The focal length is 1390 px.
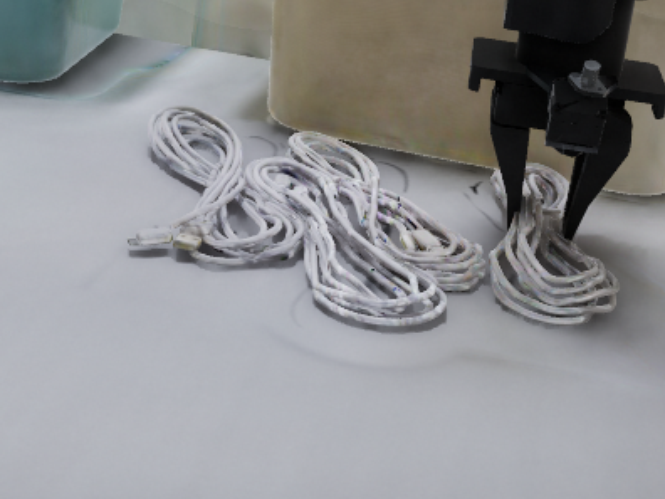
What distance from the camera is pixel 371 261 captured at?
69.4 cm

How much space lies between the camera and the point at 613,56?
2.282 ft

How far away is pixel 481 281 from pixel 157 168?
0.677 feet

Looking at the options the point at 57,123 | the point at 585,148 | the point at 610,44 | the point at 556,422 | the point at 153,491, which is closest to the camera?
the point at 153,491

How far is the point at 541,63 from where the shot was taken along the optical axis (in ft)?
2.288

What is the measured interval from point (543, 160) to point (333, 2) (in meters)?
0.160

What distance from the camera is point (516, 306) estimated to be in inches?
26.25

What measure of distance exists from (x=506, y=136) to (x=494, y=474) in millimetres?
223

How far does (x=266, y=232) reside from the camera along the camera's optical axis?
68.6 cm

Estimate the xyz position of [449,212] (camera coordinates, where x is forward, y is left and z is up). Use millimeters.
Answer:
(786, -66, 21)

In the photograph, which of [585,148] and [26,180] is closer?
[585,148]

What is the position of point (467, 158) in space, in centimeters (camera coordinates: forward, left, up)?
(85.8, -8.3, 5.6)

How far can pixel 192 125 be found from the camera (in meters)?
0.837

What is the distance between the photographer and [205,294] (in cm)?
65.3

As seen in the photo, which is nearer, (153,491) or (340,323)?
(153,491)

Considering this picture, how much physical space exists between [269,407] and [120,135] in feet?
1.059

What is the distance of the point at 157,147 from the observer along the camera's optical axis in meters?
0.806

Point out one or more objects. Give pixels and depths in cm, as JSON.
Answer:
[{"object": "white cable hank", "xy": [429, 256], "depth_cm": 68.9}]
